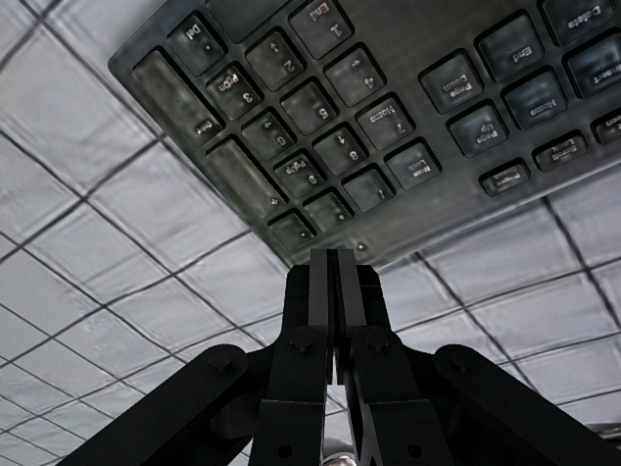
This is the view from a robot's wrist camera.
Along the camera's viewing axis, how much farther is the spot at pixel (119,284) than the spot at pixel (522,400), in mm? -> ~165 mm
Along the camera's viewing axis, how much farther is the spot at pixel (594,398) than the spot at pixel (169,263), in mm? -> ~40 mm
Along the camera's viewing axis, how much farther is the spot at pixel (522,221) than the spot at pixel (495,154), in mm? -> ~42 mm
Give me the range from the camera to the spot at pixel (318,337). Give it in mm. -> ~108 mm
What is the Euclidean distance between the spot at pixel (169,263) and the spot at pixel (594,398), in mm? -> ~267 mm
